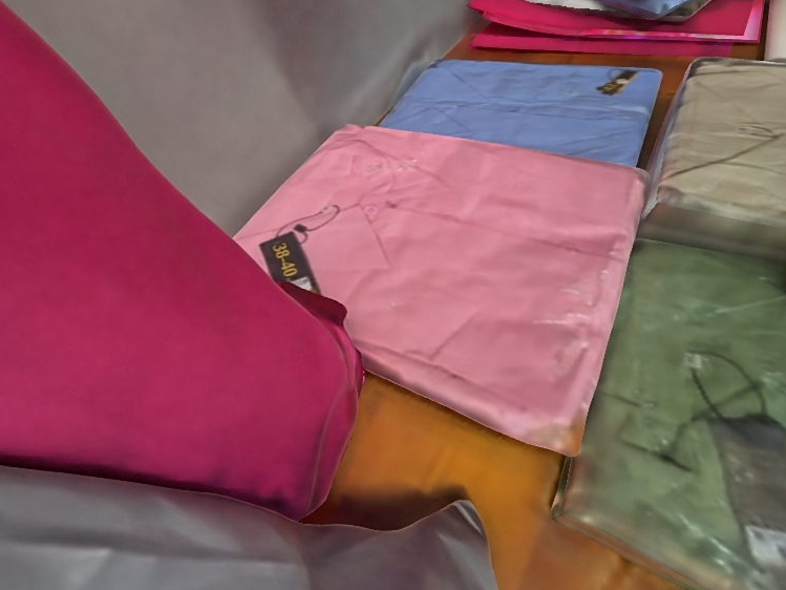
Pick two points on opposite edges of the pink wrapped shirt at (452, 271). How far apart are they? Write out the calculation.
True size ≈ 29.7 cm
Edges: (252, 217), (615, 315)
Apparent size = sqrt((615 - 252)^2 + (315 - 217)^2) = 376 px
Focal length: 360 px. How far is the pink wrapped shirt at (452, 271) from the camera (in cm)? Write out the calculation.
Distance = focal length * true size / apparent size = 360 * 29.7 / 376 = 28.4 cm
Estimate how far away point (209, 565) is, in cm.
9.4
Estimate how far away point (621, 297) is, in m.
0.26
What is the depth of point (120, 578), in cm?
7.8
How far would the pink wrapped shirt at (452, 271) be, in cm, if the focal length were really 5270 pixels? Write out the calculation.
Distance = focal length * true size / apparent size = 5270 * 29.7 / 376 = 416.3 cm
